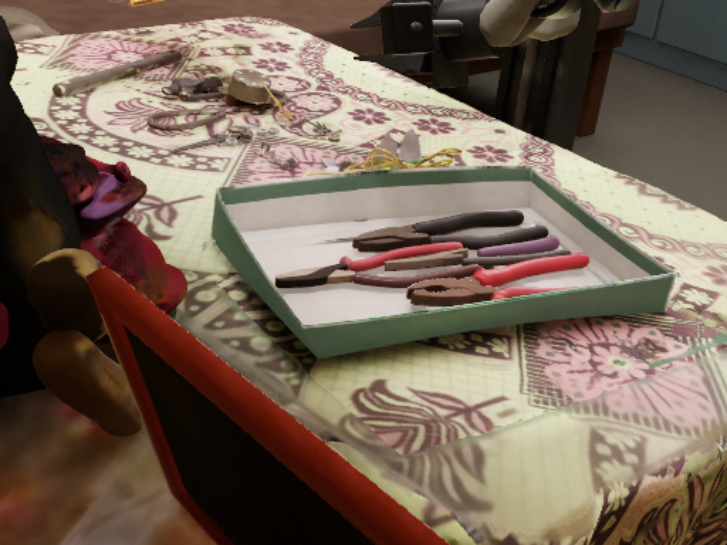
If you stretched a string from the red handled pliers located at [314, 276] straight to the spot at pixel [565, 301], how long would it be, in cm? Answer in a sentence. The real-world distance between the red handled pliers located at [314, 276] and the spot at pixel [565, 301] is approximately 21.8 centimetres.
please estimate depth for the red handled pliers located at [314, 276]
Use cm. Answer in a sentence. The camera sees the red handled pliers located at [314, 276] at a depth of 93.6 centimetres.
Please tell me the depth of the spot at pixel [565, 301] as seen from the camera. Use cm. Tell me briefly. The spot at pixel [565, 301] sits 91.1 centimetres from the camera.
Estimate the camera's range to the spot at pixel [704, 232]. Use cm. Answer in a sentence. Measured from the camera, the spot at pixel [704, 232] is 114.8 centimetres away.
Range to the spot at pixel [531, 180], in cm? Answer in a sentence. Relative to the camera, the spot at pixel [531, 180] sits at a depth of 113.8 centimetres.
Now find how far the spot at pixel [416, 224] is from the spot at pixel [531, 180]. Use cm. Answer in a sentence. Taking depth into account, the spot at pixel [531, 180] and the spot at pixel [416, 224] are 17.1 centimetres apart.
